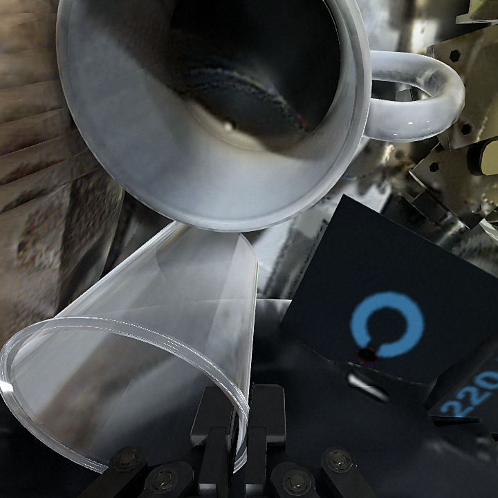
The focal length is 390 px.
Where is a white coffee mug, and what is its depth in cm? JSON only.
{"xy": [204, 95], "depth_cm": 16.3}
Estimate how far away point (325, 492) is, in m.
0.078
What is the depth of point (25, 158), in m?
0.103
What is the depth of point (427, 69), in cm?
13.4
